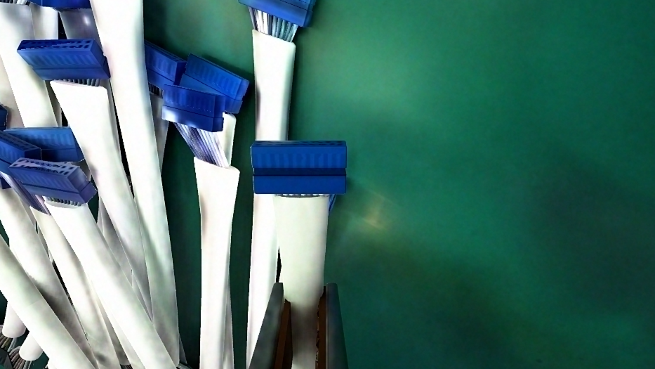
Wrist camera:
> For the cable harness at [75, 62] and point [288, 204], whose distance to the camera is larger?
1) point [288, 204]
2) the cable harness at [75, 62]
2
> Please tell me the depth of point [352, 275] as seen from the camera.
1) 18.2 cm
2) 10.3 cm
1
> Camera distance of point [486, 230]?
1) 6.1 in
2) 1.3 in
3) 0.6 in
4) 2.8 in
1
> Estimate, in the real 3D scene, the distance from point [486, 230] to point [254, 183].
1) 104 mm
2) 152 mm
1
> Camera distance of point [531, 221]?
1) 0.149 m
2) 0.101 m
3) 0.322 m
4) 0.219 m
1
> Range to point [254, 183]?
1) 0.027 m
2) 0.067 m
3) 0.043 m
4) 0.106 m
4
